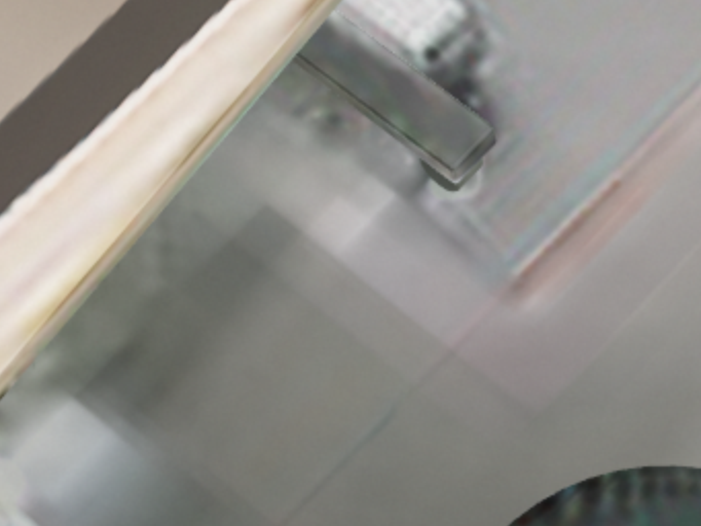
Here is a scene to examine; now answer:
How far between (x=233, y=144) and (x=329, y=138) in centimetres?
9.0

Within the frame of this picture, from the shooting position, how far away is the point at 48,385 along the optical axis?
232.9cm

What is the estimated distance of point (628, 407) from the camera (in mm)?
2251

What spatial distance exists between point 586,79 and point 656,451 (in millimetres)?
378

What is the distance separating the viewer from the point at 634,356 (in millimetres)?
2271

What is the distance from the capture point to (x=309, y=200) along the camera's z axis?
93.69 inches

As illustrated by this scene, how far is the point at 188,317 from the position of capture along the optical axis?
2.342m

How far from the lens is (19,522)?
227.3 cm

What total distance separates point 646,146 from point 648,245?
0.331 ft

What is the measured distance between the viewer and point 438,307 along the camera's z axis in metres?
2.316

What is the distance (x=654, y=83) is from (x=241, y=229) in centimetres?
40.5

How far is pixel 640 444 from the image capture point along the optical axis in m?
2.234

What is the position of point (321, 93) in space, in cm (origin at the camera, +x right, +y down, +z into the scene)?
(-2.7, -15.8, 242.8)

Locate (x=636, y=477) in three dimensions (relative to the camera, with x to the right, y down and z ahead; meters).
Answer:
(0.196, 0.147, 1.766)

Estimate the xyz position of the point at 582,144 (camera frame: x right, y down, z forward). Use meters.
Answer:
(0.213, -0.109, 2.371)

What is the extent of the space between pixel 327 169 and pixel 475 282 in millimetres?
183

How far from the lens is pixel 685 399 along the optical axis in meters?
2.247
